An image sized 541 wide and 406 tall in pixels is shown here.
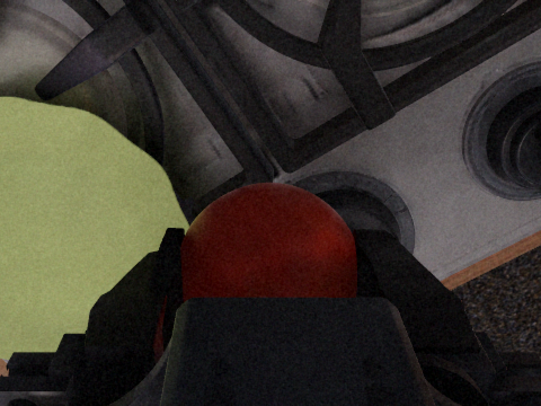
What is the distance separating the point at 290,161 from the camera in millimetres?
192

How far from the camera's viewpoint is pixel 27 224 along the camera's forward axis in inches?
7.14

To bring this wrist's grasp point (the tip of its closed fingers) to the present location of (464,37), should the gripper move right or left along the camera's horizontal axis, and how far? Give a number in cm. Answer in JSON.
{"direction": "right", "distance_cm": 5.8}

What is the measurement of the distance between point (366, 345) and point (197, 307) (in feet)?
0.068

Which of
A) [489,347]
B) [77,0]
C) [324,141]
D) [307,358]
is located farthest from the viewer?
[324,141]

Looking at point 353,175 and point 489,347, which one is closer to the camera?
point 489,347

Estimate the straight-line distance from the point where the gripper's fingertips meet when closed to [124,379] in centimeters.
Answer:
5.6

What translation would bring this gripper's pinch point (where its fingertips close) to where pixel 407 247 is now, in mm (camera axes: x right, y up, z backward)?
(51, 1, -73)

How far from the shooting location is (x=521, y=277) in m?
0.887

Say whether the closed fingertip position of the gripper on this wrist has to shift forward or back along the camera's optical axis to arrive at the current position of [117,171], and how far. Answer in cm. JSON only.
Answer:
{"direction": "forward", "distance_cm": 3.1}

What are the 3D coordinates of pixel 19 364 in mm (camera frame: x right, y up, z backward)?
(-46, -30, -105)

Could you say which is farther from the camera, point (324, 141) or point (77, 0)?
point (324, 141)

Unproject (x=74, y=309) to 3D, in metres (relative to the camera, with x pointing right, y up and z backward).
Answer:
(-0.068, -0.037, -0.198)

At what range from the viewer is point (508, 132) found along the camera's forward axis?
19.0cm

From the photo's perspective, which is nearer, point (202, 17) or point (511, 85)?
point (202, 17)

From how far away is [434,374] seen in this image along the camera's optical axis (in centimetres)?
8.9

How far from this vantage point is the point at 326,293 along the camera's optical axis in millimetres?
125

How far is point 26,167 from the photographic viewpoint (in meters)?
0.174

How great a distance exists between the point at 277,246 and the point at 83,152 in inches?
3.16

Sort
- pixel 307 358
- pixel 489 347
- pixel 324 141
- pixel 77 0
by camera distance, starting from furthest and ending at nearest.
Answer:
pixel 324 141 → pixel 77 0 → pixel 489 347 → pixel 307 358

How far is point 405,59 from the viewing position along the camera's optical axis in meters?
0.175

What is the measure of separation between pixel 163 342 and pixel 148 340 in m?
0.011

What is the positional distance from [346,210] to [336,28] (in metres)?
0.062

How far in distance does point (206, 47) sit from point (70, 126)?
1.84 inches

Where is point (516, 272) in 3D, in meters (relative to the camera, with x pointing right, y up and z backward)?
(0.366, -0.103, -0.882)

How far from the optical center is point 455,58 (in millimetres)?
179

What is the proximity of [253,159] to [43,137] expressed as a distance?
65 millimetres
